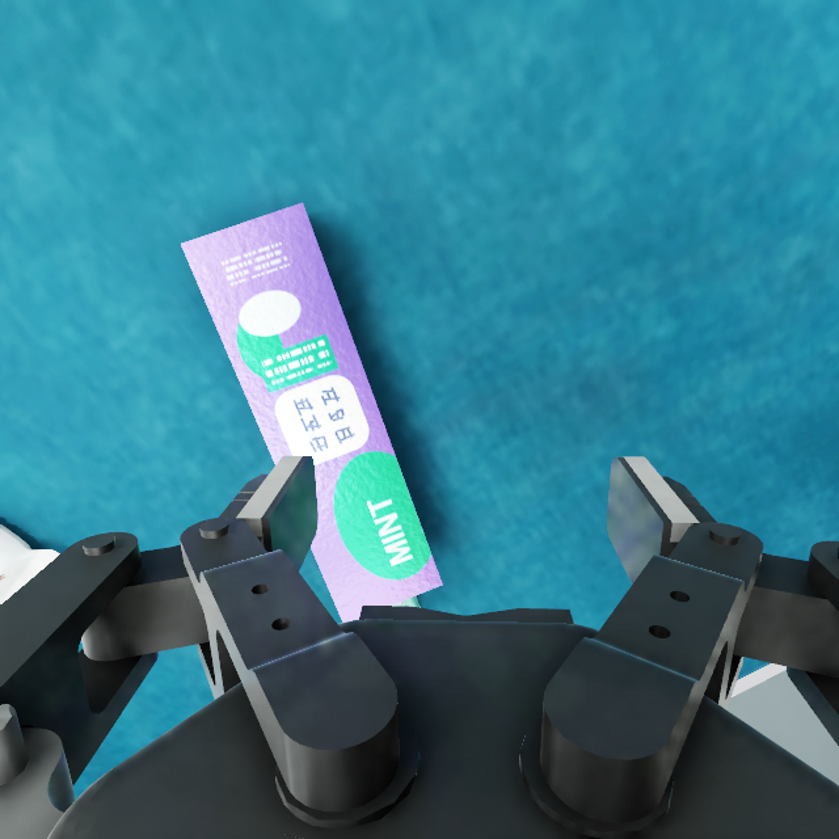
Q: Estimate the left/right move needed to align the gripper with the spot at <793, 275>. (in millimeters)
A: right 154
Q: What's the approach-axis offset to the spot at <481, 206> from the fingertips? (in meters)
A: 0.149
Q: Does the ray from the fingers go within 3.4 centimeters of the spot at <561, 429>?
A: No.
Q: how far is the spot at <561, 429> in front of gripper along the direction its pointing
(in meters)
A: 0.149
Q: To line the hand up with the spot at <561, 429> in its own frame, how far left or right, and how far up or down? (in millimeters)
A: right 53, down 34
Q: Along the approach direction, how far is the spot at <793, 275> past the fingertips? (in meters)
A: 0.151
